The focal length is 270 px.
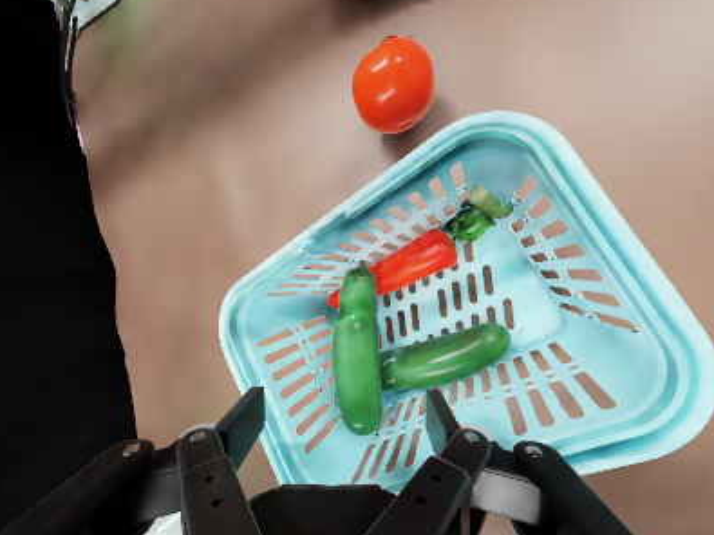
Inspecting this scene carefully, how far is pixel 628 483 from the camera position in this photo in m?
0.231

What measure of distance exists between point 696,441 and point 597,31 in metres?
0.378

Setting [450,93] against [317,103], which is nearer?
[450,93]

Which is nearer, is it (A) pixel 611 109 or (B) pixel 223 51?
(A) pixel 611 109

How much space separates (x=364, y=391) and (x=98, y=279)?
1.908 feet

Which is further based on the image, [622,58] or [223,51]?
[223,51]

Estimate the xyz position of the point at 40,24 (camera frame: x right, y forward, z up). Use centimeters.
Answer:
(-64.8, 60.8, 49.9)

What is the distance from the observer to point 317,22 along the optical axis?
368 mm

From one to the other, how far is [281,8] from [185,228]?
35.7 cm

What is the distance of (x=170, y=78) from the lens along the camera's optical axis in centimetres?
48.7

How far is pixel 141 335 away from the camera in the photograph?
1.743ft

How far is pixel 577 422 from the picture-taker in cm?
14.3

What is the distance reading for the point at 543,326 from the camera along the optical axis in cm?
25.8

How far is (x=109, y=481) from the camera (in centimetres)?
7.7

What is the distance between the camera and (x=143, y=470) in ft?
0.284

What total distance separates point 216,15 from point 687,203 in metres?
0.642

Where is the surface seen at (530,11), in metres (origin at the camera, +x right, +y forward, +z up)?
(0.174, 0.267, 0.252)
